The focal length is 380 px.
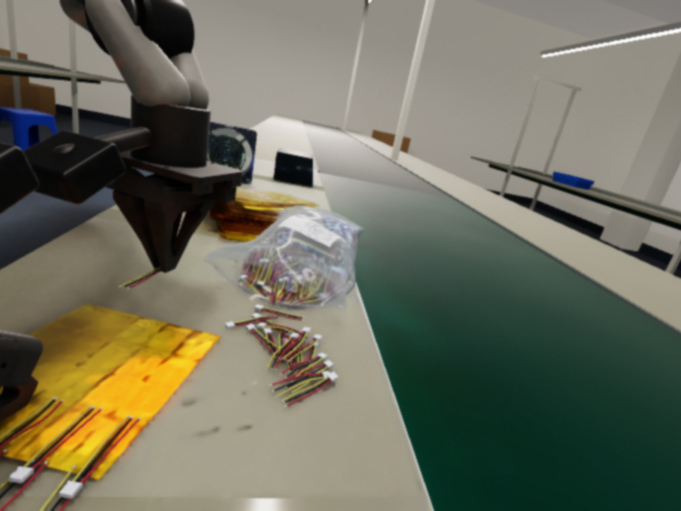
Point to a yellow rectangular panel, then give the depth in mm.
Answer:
(64,427), 230 mm

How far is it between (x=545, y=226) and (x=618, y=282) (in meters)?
0.495

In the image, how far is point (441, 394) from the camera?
329 millimetres

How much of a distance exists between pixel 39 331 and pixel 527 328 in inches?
19.68

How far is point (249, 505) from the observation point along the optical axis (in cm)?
20.5

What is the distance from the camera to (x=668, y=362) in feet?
1.525

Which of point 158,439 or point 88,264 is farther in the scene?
point 88,264

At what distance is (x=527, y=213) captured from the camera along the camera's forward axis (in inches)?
54.66

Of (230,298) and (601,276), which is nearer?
(230,298)

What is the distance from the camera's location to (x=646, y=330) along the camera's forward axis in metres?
0.552

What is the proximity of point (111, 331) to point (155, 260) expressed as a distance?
0.070 m

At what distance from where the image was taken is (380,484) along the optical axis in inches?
8.97

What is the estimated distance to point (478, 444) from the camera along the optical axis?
0.281 meters

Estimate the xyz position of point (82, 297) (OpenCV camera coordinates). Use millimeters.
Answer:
(-228, 37, 359)

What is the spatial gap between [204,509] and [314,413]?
0.297 feet

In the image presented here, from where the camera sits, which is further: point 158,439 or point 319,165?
point 319,165

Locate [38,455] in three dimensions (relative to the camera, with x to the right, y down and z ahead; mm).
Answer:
(-156, 104, 212)

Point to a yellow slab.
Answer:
[260,194]

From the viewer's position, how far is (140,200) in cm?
32.4
